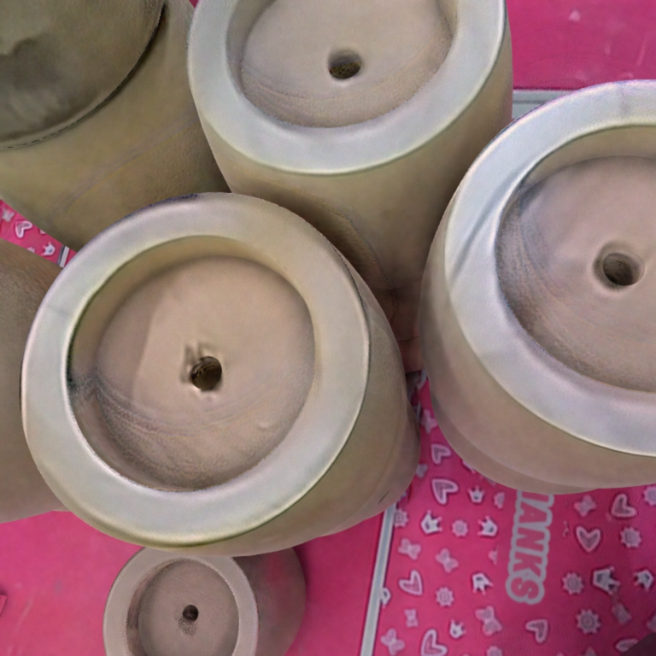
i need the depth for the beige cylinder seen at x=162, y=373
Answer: 211 mm
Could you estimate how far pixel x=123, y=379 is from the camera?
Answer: 213 mm
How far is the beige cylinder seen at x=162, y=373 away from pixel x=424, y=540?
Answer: 393 mm
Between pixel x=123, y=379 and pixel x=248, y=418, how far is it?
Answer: 51 mm
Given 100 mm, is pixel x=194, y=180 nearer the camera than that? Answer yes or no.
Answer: no
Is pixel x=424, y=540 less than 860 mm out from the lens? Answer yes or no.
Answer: yes
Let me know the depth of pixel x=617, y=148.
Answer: 199 mm
